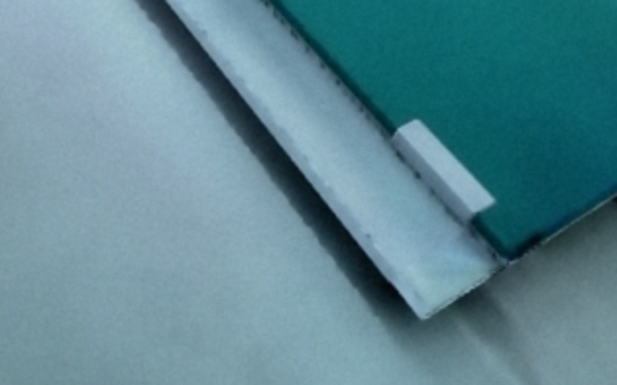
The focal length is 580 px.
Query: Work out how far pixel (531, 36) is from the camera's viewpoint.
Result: 9.2 inches
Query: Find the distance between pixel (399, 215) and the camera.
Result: 7.4 inches
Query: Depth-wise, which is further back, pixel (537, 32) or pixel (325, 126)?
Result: pixel (537, 32)
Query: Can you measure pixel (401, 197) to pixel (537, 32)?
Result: 3.6 inches
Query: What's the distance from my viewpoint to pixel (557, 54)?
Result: 9.1 inches
